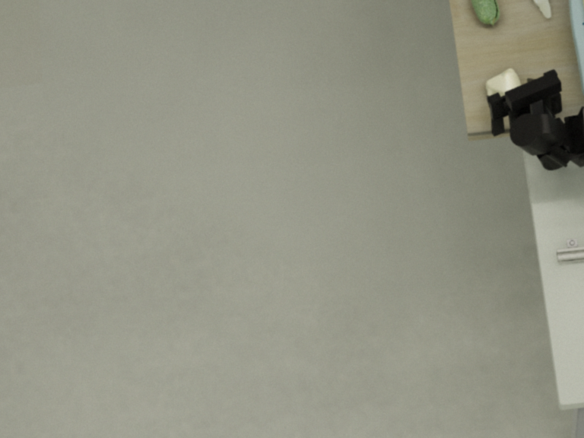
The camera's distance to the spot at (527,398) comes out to fifteen feet.
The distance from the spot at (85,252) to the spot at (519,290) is three feet.
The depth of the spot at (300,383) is fifteen feet.
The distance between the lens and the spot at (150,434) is fifteen feet.
